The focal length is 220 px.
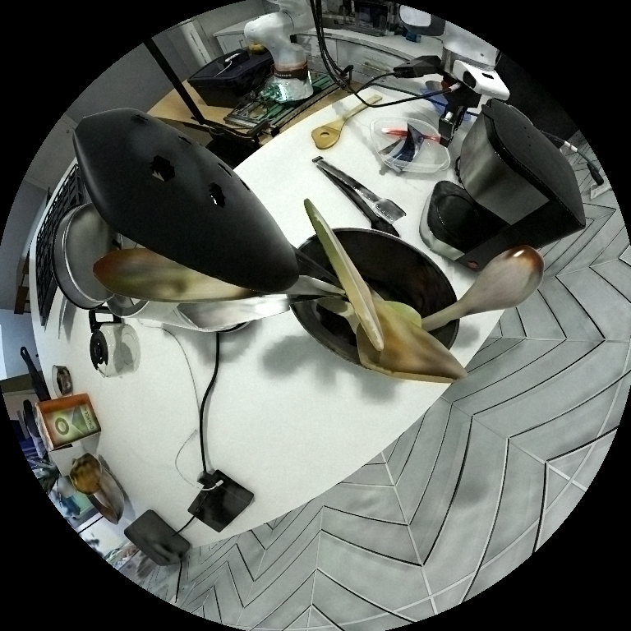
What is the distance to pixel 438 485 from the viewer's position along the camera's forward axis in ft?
0.601

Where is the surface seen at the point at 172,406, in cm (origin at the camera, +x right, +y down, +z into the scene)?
(-31.4, 19.9, 38.9)

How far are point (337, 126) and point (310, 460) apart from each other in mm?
715

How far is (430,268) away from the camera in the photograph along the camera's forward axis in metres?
0.218

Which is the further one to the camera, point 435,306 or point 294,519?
point 294,519

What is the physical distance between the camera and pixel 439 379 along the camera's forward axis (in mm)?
79

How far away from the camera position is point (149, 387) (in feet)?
1.302

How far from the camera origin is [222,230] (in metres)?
0.051

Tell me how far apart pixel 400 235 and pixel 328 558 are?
53.3cm

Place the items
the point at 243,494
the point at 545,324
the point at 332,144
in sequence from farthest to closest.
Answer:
the point at 332,144 > the point at 243,494 > the point at 545,324

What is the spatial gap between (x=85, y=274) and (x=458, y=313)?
364 millimetres

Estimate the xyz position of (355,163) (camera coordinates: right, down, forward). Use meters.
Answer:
(0.083, -0.317, 0.383)

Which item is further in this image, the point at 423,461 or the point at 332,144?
the point at 332,144

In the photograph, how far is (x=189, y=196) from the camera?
4.2 cm

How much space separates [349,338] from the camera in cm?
35.7

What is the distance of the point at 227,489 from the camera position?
331mm

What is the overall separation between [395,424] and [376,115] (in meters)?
0.703
